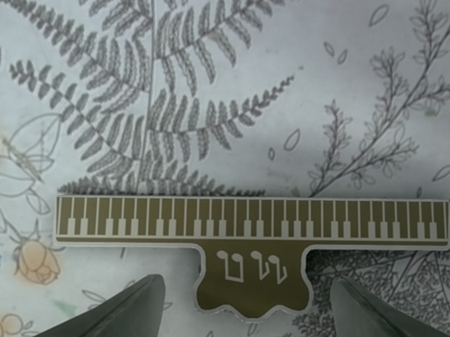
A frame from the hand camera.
What is the projected distance from the fingertips to the piano-key patterned holder along the approach direction?

About 0.011m along the axis.

Which direction and how far sideways to align the fingertips with pixel [337, 103]?

0.034m right or so.

Is pixel [337, 103] beyond where the jaws end up after a 0.03m advance along their pointing direction? Yes or no?

Yes.

how much distance between gripper fingers and pixel [195, 233]

Something like 0.024m.

Say whether the arm needs to shift left or right to align with pixel [306, 238].

Right!

How far does the TCP still need to travel forward to reach the level of pixel [306, 238]?

Estimated 0.010m.

